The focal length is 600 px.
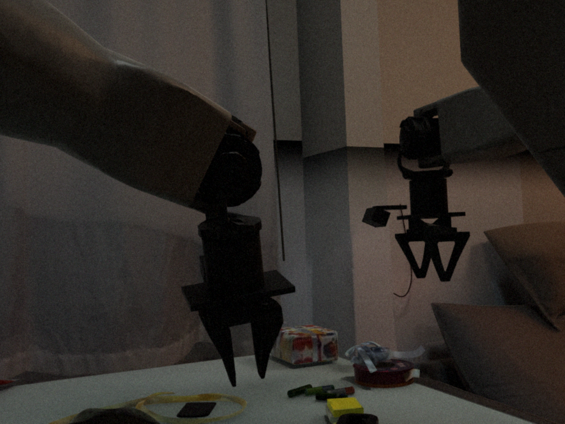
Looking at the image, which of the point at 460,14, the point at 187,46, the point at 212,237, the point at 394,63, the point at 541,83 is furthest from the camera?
the point at 394,63

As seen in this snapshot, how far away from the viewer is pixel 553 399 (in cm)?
149.1

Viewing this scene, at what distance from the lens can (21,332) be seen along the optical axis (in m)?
1.235

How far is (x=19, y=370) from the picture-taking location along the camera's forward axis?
1.223 meters

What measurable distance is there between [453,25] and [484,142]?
131.0 cm

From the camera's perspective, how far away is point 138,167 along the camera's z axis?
46.0 centimetres

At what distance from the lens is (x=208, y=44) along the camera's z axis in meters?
1.583

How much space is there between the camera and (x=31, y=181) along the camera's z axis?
1.293 metres

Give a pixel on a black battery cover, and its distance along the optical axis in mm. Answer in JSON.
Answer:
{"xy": [195, 408], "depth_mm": 790}

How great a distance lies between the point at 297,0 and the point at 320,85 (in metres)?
0.299

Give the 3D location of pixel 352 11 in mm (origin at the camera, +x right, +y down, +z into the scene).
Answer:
(185, -526, 1570)

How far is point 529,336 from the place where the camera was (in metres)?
1.656

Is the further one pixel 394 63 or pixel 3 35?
pixel 394 63

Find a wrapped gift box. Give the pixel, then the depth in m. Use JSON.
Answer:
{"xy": [312, 341], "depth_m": 1.028}

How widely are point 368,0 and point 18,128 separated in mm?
1356

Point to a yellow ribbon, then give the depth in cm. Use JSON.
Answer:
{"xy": [161, 400], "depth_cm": 83.2}

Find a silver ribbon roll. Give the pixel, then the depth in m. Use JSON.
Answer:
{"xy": [382, 353], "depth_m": 0.887}

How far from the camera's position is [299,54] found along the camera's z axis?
1743mm

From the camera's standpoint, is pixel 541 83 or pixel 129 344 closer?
pixel 541 83

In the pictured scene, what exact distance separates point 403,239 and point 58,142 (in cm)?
64.6

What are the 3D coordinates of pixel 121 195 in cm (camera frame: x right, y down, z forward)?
(-36.6, -3.8, 135.9)
